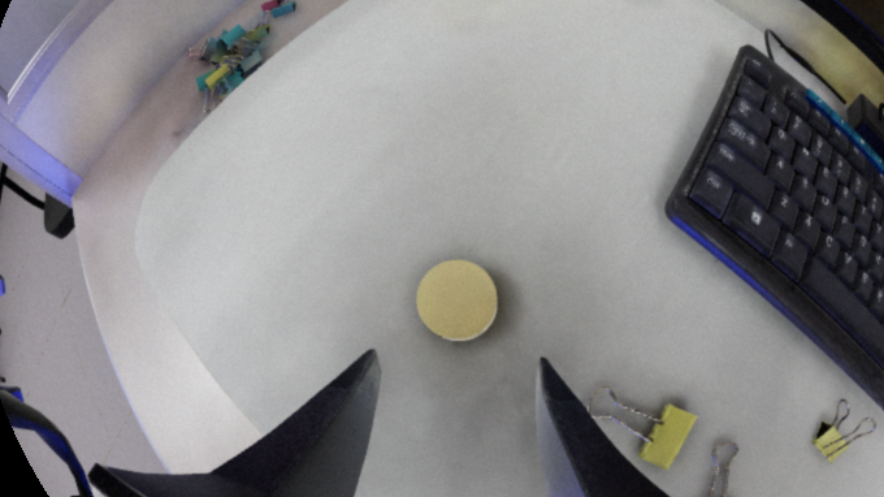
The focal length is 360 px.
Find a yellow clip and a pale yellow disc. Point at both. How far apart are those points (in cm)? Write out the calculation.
Yellow clip: pixel (666, 444), depth ≈ 11.8 cm
Pale yellow disc: pixel (462, 315), depth ≈ 13.6 cm
Difference across the image ≈ 10.1 cm
Depth difference = 13.6 - 11.8 = 1.8 cm
Total distance = sqrt(difference across the image^2 + depth difference^2) = sqrt(10.1^2 + 1.8^2) = 10.3 cm
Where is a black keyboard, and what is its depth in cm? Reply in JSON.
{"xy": [835, 230], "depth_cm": 13.7}
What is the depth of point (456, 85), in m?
0.197
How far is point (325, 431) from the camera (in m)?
0.064
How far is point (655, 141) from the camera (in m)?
0.184
